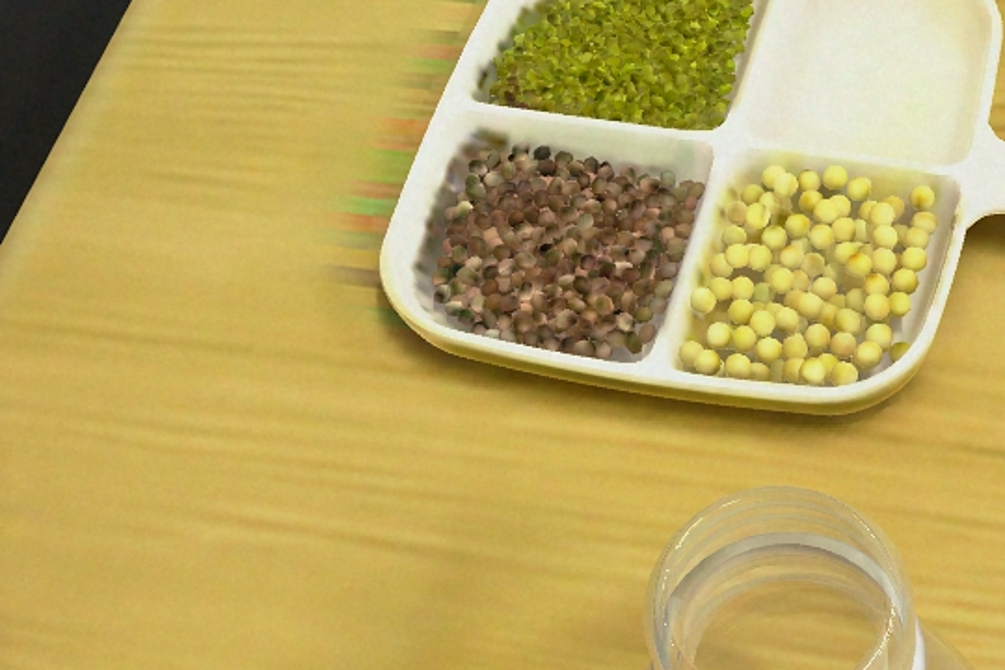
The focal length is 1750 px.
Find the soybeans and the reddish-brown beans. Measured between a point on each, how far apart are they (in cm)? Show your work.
Soybeans: at (702, 300), depth ≈ 47.5 cm
Reddish-brown beans: at (646, 216), depth ≈ 50.3 cm
Gap across the image ≈ 2.7 cm
Depth gap = 50.3 − 47.5 = 2.8 cm
Distance = √(gap across the image² + depth gap²) = √(2.7² + 2.8²) = 3.9 cm
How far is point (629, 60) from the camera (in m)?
0.534
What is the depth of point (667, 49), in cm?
53.4
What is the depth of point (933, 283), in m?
0.473
